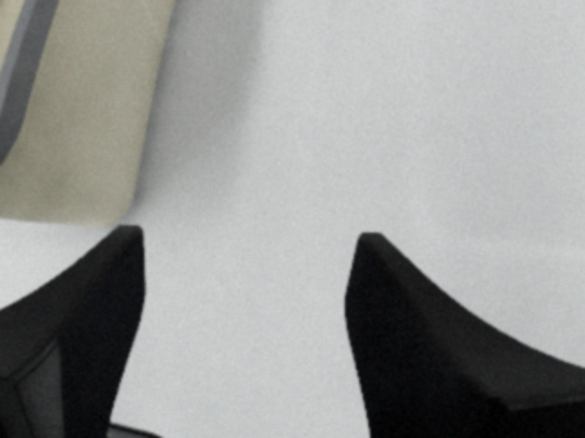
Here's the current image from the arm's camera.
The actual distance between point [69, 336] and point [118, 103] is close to 10.5 inches.
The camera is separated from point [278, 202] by 15.4 inches.
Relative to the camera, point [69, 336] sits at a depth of 3.0 inches.
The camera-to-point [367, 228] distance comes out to 15.2 inches.
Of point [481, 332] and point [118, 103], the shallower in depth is point [481, 332].
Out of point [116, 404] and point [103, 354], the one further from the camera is point [116, 404].
